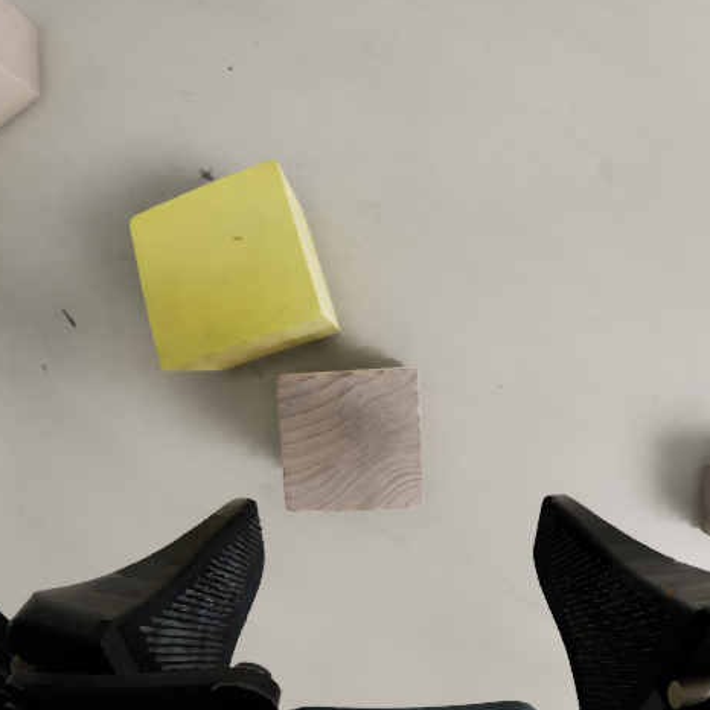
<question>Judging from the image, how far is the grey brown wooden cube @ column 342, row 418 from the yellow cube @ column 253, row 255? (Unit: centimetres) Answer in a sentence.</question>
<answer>It's about 6.3 cm.</answer>
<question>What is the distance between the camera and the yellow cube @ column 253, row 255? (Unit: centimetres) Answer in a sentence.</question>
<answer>It's 15.0 cm away.</answer>
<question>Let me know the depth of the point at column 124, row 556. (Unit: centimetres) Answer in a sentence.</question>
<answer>That's 21.2 cm.</answer>
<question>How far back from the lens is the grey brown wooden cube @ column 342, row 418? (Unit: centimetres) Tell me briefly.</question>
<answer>Depth: 15.7 cm.</answer>
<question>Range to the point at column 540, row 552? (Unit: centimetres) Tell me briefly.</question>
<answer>Looks like 10.9 cm.</answer>
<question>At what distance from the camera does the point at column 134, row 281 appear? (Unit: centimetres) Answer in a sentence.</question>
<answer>I'd estimate 21.6 cm.</answer>
